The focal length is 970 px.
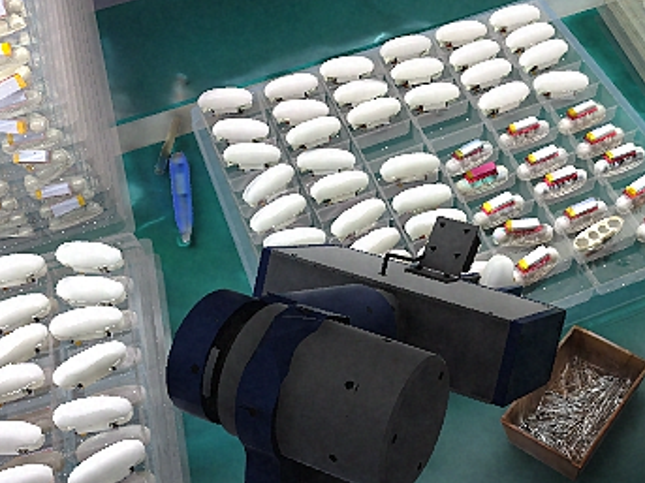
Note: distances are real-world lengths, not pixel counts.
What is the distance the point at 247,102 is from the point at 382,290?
65.0 cm

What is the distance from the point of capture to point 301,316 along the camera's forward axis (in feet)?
1.201

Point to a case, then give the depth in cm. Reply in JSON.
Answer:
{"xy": [104, 478], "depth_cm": 79.4}

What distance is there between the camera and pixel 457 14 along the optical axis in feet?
3.976

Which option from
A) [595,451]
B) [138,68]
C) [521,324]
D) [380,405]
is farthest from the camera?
[138,68]

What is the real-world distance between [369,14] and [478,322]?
82.8 centimetres

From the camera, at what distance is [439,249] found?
0.569 metres

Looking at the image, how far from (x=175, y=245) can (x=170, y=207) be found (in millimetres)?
55

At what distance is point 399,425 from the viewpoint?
335 millimetres

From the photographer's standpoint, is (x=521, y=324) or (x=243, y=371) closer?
(x=243, y=371)

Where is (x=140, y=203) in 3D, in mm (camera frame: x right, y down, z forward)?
(-196, -41, 1090)

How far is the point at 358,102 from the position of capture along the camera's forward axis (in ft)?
3.614

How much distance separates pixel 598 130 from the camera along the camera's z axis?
101.1cm

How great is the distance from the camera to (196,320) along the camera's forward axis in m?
0.374

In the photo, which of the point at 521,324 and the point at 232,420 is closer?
the point at 232,420

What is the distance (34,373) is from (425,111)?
0.500 m

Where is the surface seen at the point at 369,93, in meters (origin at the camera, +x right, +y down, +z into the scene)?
(0.053, -0.167, 1.095)

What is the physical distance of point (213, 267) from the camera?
1.016m
